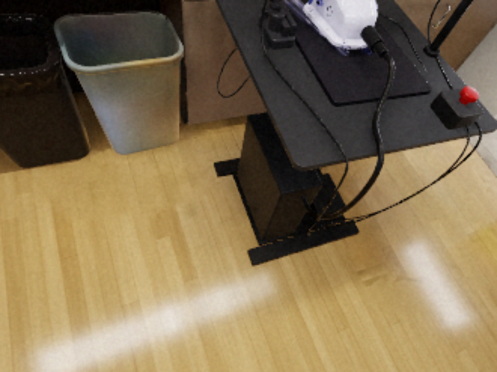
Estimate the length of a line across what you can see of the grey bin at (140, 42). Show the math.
Physical span ~ 55.3 cm
Edges: (117, 12), (124, 154)
Span in the image = sqrt((124 - 117)**2 + (154 - 12)**2) = 142 px
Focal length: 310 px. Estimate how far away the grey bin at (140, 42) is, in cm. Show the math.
Depth = focal length * physical span / span in the image = 310 * 55.3 / 142 = 120.7 cm
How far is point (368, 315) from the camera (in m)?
1.330
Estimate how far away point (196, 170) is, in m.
1.482
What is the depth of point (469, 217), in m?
1.704
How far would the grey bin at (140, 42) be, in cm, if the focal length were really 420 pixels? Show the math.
Depth = focal length * physical span / span in the image = 420 * 55.3 / 142 = 163.6 cm
